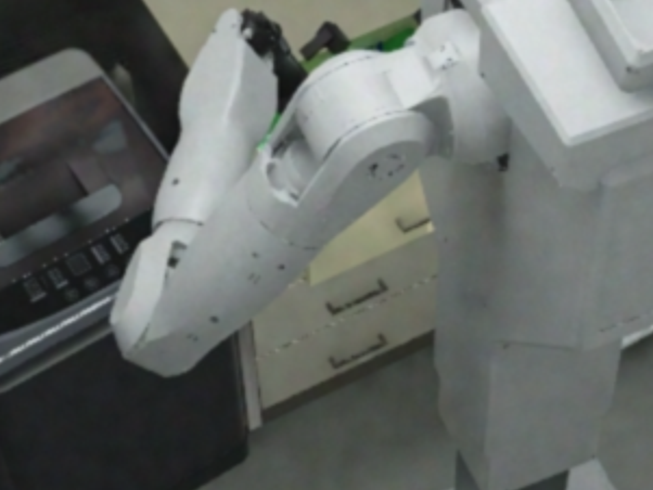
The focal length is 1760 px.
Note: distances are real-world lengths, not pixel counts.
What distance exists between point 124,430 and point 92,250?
372mm

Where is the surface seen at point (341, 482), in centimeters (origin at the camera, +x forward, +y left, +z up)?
(317.2, -2.7, -42.7)

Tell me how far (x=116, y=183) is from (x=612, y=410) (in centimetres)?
107.8

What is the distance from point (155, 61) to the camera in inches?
106.46

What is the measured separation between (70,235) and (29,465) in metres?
0.391

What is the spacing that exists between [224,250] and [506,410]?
1.678ft

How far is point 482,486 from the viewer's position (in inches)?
91.96

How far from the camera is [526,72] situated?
1521 millimetres

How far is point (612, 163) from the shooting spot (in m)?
1.540

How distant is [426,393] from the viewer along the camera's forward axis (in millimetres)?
3278

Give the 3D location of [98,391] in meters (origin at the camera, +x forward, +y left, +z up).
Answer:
(2.757, 0.358, -0.230)

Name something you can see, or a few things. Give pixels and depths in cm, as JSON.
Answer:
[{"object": "cabinet drawer", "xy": [387, 328], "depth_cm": 321.2}]

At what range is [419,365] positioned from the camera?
3.314m

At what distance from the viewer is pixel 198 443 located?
3.057 m

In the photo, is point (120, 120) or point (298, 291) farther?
point (298, 291)

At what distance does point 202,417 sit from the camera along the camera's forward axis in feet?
9.857

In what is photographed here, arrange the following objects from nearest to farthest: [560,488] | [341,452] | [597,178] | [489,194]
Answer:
[597,178]
[489,194]
[560,488]
[341,452]

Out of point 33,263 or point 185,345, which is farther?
point 33,263
